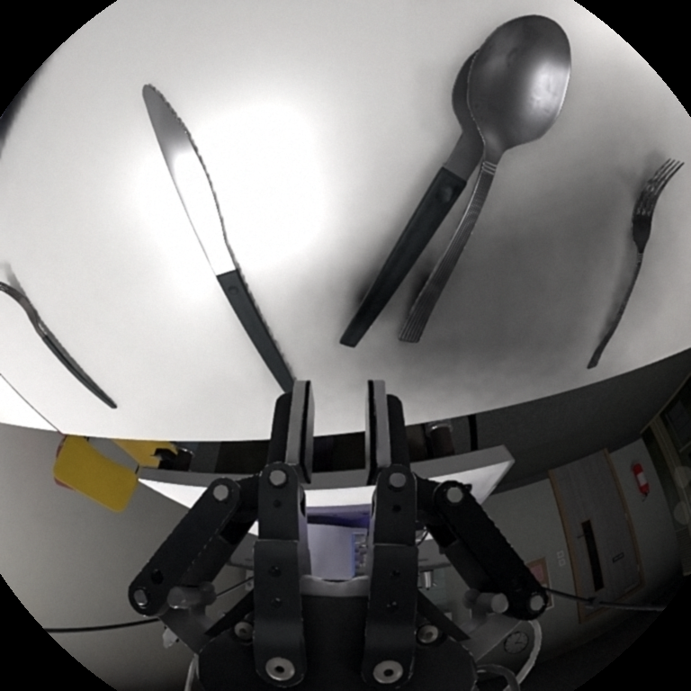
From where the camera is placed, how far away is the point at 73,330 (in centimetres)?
16.1

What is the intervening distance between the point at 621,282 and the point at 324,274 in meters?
0.211

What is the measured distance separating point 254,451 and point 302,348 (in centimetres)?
42.1

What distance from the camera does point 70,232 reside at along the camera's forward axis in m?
0.107

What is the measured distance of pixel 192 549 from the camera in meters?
0.061

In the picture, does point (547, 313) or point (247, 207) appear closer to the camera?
point (247, 207)

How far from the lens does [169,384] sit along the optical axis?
0.206 meters

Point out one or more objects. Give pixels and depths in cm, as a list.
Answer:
- silver spoon (527, 88): 6.3 cm
- fork (641, 238): 10.5 cm
- black-handled knife (236, 291): 14.2 cm

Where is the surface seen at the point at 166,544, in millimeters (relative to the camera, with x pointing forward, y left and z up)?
(60, 55, -61)

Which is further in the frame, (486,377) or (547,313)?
(486,377)

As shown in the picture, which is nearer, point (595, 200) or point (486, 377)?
point (595, 200)

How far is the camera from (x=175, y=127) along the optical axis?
8.1 centimetres

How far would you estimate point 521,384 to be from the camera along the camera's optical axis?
0.211 m

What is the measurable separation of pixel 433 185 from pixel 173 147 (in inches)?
4.51

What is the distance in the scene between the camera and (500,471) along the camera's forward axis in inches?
12.23

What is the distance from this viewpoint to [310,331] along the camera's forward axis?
16.8 cm

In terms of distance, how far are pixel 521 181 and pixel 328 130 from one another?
0.298 ft

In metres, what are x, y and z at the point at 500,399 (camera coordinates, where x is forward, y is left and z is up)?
(0.225, -0.138, -0.048)
